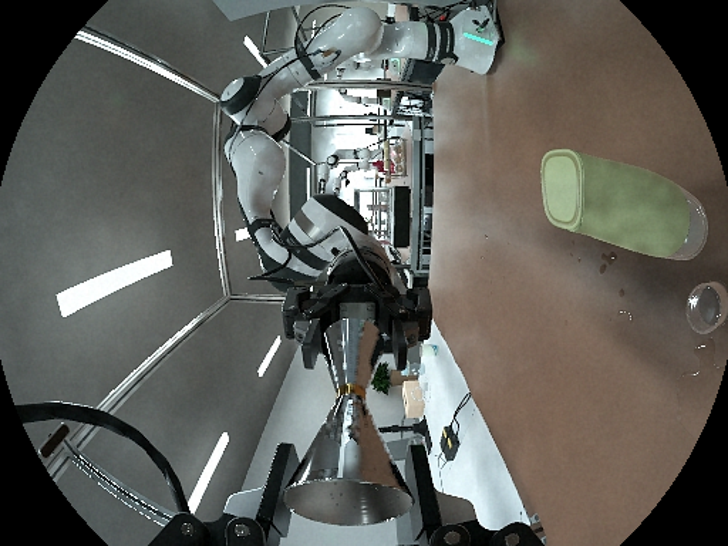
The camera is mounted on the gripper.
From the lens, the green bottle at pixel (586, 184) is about 9.7 cm away.
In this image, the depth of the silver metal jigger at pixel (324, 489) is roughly 8.2 cm.
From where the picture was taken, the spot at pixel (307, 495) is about 7.6 cm away.
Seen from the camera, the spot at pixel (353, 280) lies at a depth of 27.0 cm.
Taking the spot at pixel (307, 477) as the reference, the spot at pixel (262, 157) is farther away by 37.2 cm.
